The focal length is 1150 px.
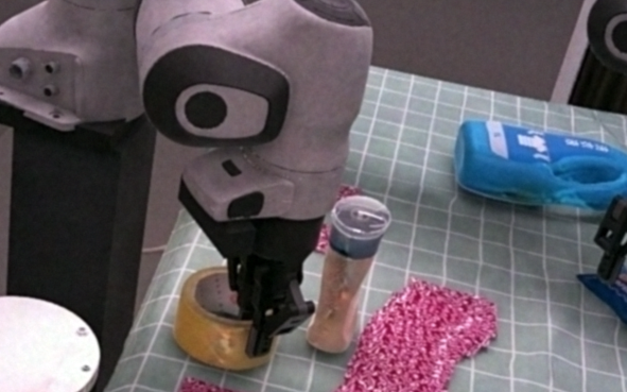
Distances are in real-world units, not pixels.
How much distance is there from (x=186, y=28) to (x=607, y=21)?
44.9 centimetres

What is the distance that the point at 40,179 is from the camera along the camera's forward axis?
141.4cm

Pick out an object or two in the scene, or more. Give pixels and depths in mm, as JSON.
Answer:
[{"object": "pink cards", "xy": [383, 385], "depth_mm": 1093}, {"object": "blue bottle", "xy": [499, 157], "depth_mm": 1400}]

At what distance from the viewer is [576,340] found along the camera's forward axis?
1219 mm

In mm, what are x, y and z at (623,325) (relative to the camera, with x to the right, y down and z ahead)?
(334, 140, 1257)

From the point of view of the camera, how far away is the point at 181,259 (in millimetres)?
1211

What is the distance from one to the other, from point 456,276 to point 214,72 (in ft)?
1.694

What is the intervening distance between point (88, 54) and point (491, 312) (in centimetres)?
54.0

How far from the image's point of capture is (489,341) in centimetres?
119.5

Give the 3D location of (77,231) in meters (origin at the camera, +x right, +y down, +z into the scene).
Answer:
(-0.298, 0.044, 1.441)

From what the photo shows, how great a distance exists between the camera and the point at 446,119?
159.3 cm

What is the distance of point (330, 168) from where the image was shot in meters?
0.927

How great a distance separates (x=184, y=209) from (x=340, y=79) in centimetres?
48.6

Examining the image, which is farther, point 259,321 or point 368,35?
point 259,321

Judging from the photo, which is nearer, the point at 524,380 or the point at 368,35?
the point at 368,35

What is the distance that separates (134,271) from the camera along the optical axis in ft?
5.241

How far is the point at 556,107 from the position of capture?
1686 millimetres
